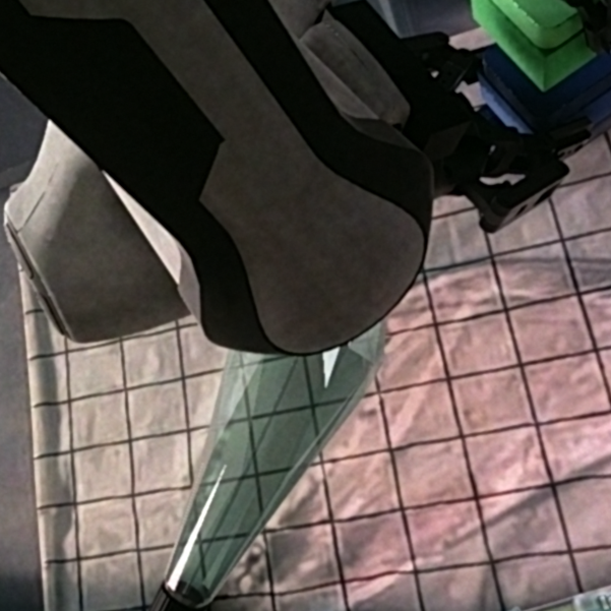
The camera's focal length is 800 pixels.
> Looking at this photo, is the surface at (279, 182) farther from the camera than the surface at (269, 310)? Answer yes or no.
No.
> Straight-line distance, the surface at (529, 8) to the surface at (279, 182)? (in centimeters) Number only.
22
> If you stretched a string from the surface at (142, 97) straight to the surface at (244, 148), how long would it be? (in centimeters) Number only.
4
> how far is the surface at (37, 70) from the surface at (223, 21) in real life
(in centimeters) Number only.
4
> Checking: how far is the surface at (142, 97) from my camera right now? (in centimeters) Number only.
18
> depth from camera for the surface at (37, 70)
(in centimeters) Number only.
17
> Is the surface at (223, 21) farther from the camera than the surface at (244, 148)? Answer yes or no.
No.
